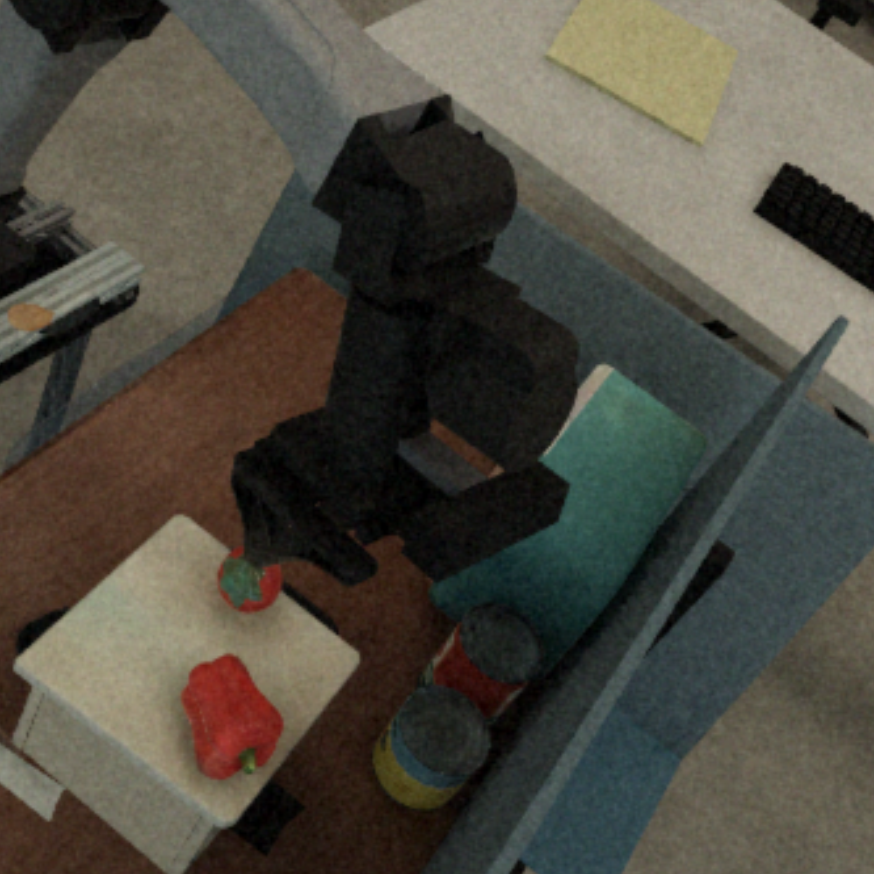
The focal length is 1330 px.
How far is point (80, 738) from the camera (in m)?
0.770
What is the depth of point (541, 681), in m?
1.003
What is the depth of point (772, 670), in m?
2.041
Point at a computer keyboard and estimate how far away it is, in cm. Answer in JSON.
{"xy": [872, 253], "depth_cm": 149.0}
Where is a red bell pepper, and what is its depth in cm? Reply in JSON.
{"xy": [221, 702], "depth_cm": 72.5}
